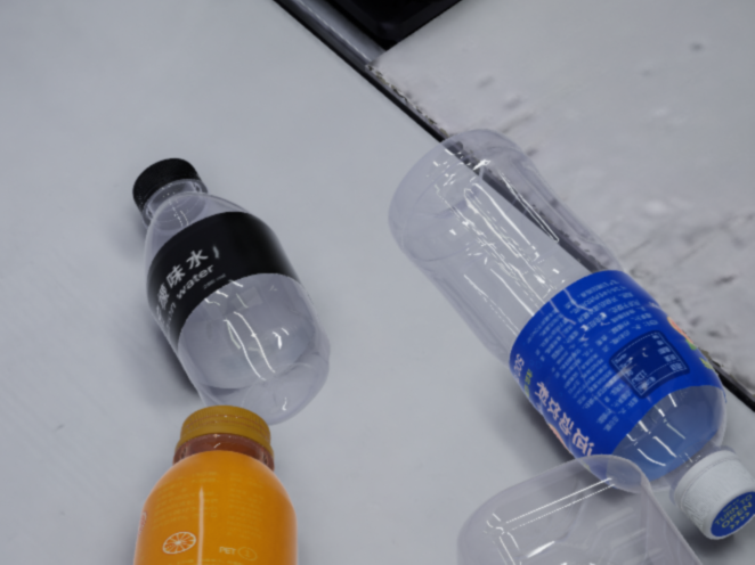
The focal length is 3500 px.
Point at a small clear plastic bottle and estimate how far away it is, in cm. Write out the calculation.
Location: (225, 319)
Opposite edges: (164, 333), (291, 264)
Apparent span = sqrt((291 - 164)**2 + (333 - 264)**2) = 145 px
Physical span ~ 6.1 cm
Depth = focal length * physical span / apparent span = 3500 * 6.1 / 145 = 147.2 cm
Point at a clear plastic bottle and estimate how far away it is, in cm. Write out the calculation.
Location: (660, 407)
Opposite edges: (509, 370), (623, 271)
Apparent span = sqrt((623 - 509)**2 + (370 - 271)**2) = 151 px
Physical span ~ 6.3 cm
Depth = focal length * physical span / apparent span = 3500 * 6.3 / 151 = 146.0 cm
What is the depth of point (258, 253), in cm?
145.4
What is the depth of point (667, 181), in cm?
154.4
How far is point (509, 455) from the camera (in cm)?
146.2
